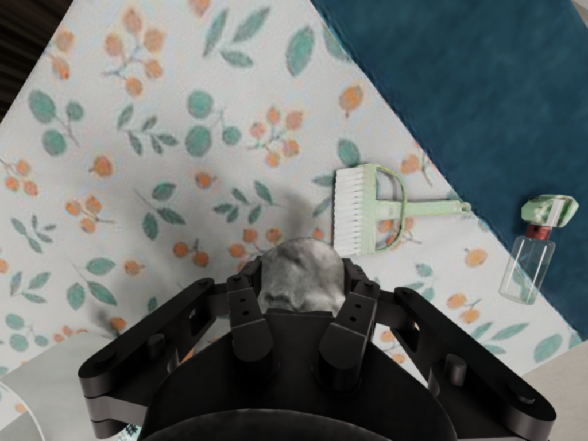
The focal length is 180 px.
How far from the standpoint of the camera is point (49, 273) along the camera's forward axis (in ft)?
0.82

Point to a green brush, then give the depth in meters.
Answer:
(357, 187), 0.193 meters

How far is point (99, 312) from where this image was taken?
0.849ft

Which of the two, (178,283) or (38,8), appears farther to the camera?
(38,8)

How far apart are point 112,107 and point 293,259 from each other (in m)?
0.27

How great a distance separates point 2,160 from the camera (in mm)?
222

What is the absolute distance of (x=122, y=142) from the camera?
211mm

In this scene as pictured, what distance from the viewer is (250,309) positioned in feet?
0.25

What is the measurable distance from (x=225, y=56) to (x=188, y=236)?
8.20 inches

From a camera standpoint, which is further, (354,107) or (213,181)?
(213,181)

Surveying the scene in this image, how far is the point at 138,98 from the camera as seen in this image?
0.660 ft

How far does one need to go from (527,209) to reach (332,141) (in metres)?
0.23

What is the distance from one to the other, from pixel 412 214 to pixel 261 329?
0.21 metres

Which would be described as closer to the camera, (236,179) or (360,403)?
(360,403)

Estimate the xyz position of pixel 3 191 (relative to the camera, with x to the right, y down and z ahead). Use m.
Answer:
(-0.374, -0.037, 0.230)

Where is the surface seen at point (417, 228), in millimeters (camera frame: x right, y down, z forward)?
(148, 9, 215)

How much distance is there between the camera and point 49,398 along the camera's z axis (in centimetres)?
16.4

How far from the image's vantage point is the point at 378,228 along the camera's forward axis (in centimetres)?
21.7

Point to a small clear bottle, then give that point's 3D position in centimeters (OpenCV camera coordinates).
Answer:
[518,283], at (25.3, 7.1, 20.1)
